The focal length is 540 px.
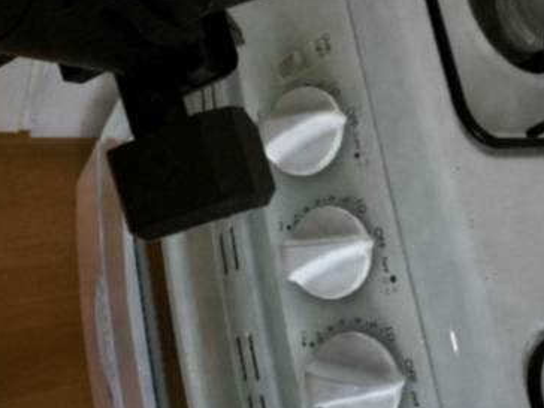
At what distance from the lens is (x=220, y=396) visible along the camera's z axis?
0.431 m

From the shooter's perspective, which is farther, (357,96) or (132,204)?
(357,96)

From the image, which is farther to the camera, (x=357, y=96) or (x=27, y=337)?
(x=27, y=337)

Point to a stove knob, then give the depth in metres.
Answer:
(342, 253), 0.279 metres

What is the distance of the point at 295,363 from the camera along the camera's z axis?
0.324 meters

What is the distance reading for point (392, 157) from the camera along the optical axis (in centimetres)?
29.0

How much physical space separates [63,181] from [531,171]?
0.978 m

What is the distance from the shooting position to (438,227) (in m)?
0.273

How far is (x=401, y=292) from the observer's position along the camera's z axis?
0.927 ft

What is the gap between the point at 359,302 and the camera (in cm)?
29.8

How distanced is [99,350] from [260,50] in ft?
2.064

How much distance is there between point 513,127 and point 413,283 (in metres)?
0.143

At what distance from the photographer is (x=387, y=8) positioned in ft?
0.980

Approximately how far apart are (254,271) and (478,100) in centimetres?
18.4

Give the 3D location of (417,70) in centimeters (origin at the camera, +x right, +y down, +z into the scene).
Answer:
(7.8, -7.1, 28.9)

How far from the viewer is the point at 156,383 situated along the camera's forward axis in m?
0.630

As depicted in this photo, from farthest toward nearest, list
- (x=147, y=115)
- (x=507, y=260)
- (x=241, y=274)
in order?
(x=241, y=274), (x=507, y=260), (x=147, y=115)

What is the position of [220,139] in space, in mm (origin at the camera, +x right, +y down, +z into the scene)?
(-18, -23, 199)
